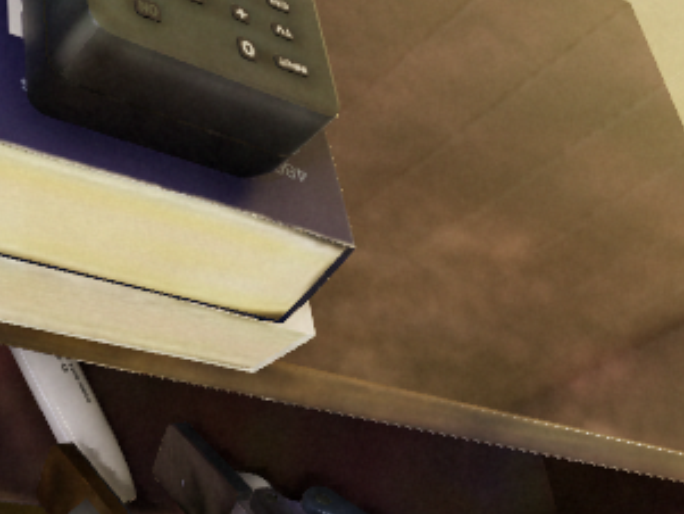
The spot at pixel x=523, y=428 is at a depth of 34.5 centimetres.
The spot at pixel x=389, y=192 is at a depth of 35.7 centimetres.
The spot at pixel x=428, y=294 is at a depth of 34.3 centimetres.
